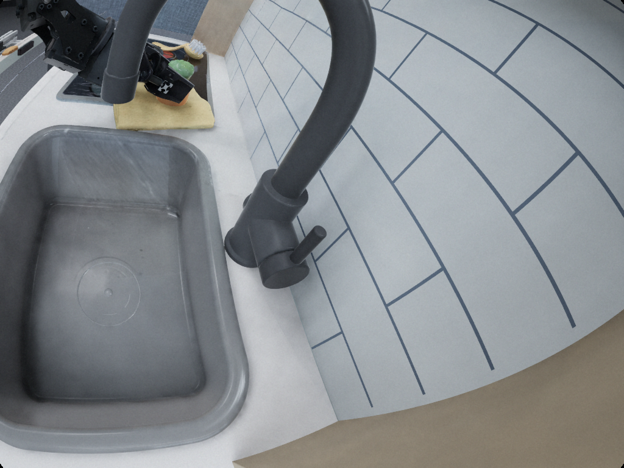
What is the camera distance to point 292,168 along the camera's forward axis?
13.8 cm

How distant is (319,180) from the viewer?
0.176 m

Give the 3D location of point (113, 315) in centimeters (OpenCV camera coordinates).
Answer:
(-15.5, 6.4, 16.2)

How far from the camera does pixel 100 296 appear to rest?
16.3cm

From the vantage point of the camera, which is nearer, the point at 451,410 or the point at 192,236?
the point at 451,410

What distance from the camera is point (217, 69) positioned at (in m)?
0.383

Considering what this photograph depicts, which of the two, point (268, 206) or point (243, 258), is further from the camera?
point (243, 258)

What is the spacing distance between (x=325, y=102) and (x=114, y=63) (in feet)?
0.380

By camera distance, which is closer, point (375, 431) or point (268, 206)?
point (375, 431)

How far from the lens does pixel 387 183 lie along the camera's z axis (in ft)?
0.431

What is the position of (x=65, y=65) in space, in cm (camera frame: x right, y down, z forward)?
(-18.6, -12.7, 11.0)

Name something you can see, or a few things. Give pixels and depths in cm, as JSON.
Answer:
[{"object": "yellow brush", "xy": [192, 49], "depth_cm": 34.2}, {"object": "tap lever", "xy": [283, 270], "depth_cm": 14.1}]

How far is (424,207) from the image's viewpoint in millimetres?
114

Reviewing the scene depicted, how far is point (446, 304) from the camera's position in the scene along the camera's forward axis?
10.2 centimetres

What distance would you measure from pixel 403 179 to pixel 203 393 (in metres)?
0.186

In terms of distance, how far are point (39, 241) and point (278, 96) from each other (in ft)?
0.863

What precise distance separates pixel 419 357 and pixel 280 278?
8.5cm

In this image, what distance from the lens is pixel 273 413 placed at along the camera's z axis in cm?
13.1
